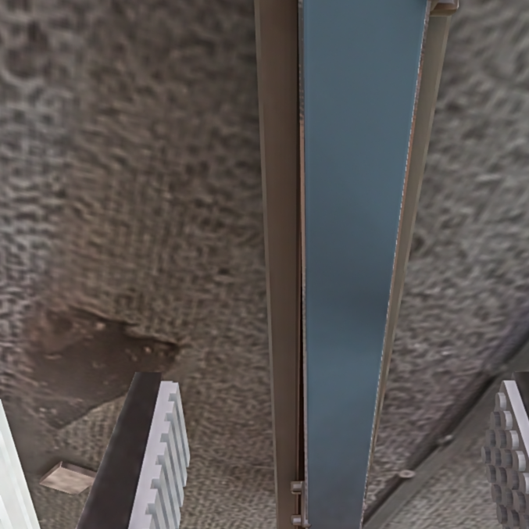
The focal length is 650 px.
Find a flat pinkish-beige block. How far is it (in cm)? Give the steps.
Location: (59, 478)
Opposite edges: (48, 471), (89, 485)
Size in the image = √((89 - 48)² + (485 - 471)²) = 43 px
Real size ≈ 1.9 cm
Depth = focal length · real size / size in the image = 650 · 1.9 / 43 = 28.7 cm
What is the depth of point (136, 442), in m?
0.10
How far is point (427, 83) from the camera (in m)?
0.12
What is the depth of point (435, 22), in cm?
10.9
